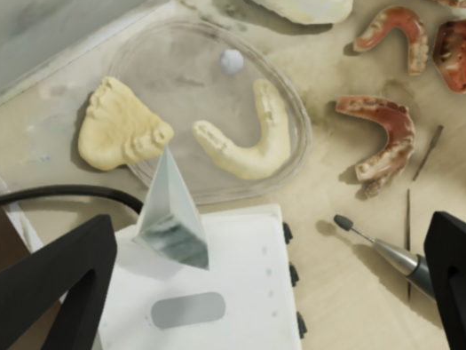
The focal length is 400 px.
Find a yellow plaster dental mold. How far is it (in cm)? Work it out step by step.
Pixel: (111, 121)
Edge pixels: (89, 163), (142, 104)
Span in the image = √((142 - 89)² + (163 - 104)²) = 79 px
Physical span ≈ 5.5 cm
Distance from the camera = focal length × physical span / span in the image = 400 × 5.5 / 79 = 27.8 cm
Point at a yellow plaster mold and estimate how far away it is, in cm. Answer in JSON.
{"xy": [250, 158], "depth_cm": 27.4}
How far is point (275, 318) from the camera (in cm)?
20.7
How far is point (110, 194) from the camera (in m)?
0.254
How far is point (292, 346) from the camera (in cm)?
21.1
